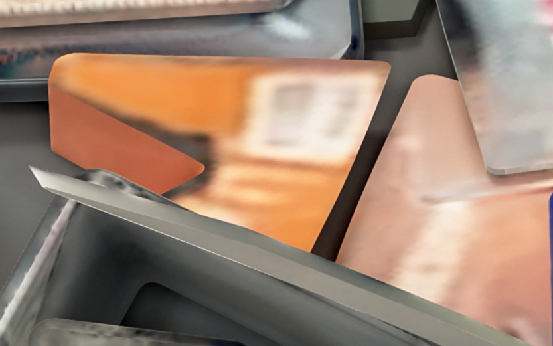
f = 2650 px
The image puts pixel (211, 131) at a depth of 590 millimetres.
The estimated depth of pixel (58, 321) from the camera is 509 millimetres.
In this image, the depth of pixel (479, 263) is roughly 579 millimetres.
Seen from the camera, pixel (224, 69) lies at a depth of 597 millimetres.
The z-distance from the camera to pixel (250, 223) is 581 millimetres.
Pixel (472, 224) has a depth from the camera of 583 millimetres.
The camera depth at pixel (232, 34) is 605 millimetres.
